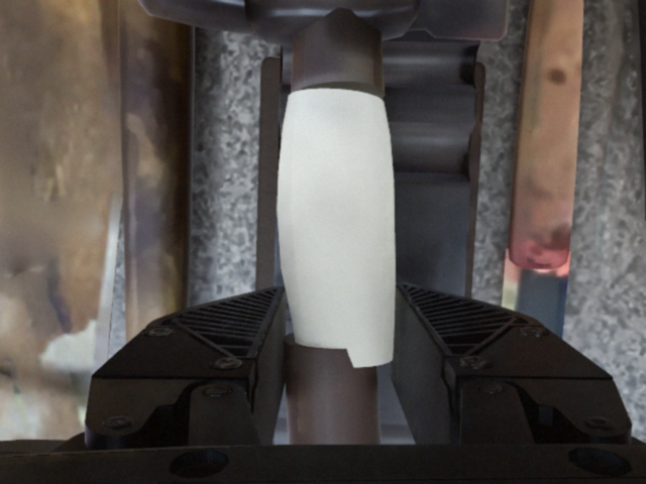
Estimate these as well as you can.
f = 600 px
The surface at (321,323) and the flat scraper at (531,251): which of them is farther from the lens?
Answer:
The flat scraper at (531,251).
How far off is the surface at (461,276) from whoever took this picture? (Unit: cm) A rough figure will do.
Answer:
18 centimeters.
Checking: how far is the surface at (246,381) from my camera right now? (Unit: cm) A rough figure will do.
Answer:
9 centimeters.
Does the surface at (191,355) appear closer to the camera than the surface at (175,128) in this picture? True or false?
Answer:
True.
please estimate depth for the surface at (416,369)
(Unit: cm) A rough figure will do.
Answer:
13 centimeters.
